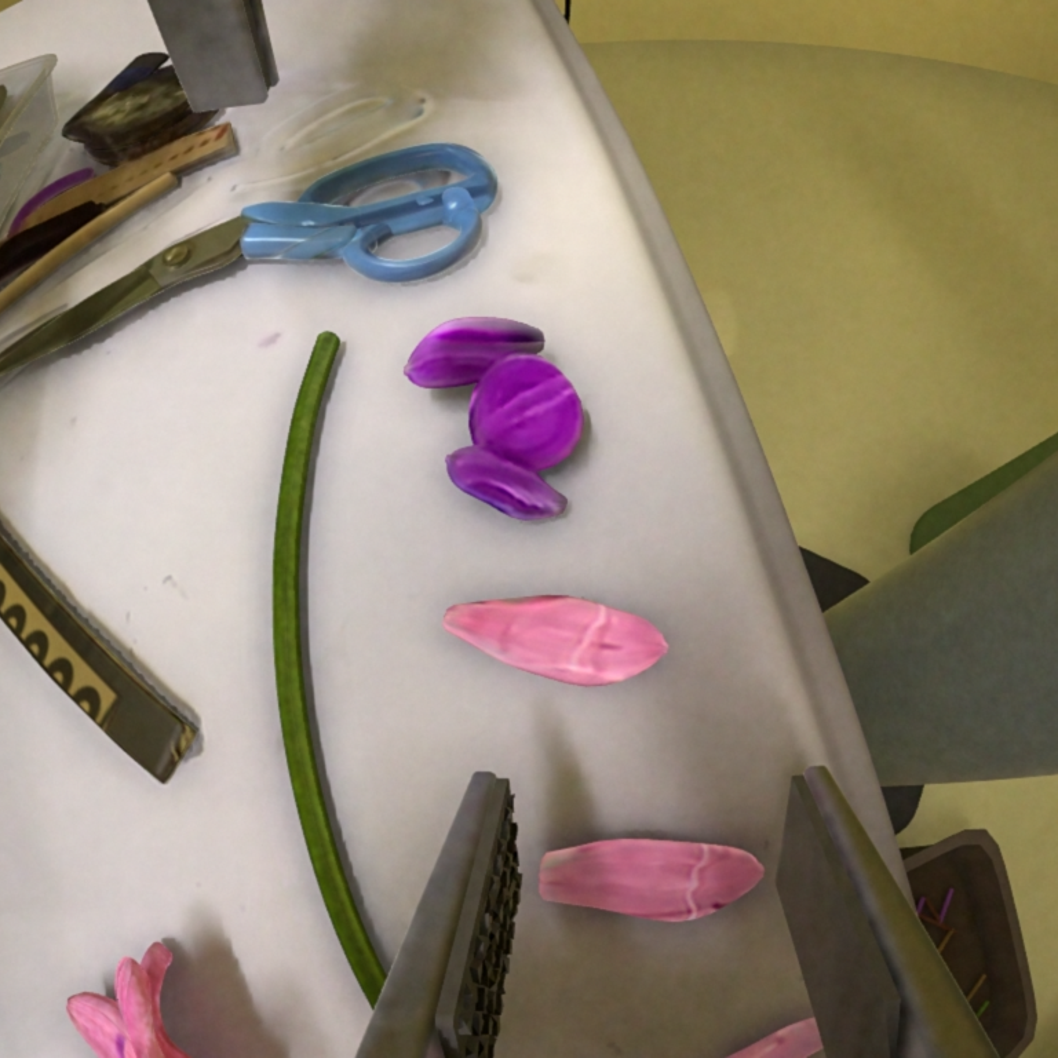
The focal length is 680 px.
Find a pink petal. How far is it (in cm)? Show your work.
Pixel: (591, 646)
Opposite edges: (452, 606), (654, 663)
Size in pixels = √((654 - 452)² + (663 - 606)²) = 210 px
True size ≈ 5.1 cm
Distance from the camera = focal length · true size / size in pixels = 680 · 5.1 / 210 = 16.5 cm
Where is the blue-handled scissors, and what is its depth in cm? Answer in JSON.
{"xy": [305, 221], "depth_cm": 19.4}
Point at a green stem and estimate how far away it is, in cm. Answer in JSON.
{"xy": [339, 900], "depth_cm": 13.1}
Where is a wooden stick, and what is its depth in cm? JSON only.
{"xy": [99, 222], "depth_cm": 19.4}
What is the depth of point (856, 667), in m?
0.441
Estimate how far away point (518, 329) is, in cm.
16.8
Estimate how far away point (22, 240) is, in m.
0.183
